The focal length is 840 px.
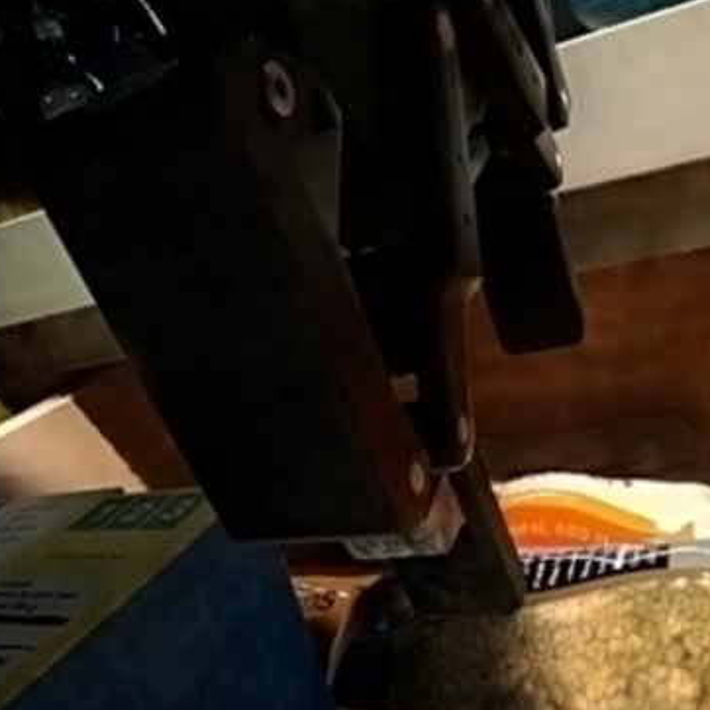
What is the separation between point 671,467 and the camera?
0.332 m

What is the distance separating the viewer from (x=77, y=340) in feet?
1.264

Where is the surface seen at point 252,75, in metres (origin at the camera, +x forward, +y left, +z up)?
(0.087, 0.010, 0.026)

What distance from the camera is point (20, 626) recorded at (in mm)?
170

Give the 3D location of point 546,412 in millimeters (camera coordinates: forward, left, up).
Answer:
(454, -105, -34)

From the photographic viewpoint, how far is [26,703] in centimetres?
14.5

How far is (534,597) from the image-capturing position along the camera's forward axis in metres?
0.223

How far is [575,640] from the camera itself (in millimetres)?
212

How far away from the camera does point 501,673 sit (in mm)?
221

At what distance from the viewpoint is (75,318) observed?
38.2 centimetres

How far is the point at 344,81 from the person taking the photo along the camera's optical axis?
0.115m

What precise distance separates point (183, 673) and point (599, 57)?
0.188 metres

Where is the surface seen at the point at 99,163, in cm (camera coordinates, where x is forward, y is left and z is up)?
(8.9, 2.6, 1.8)
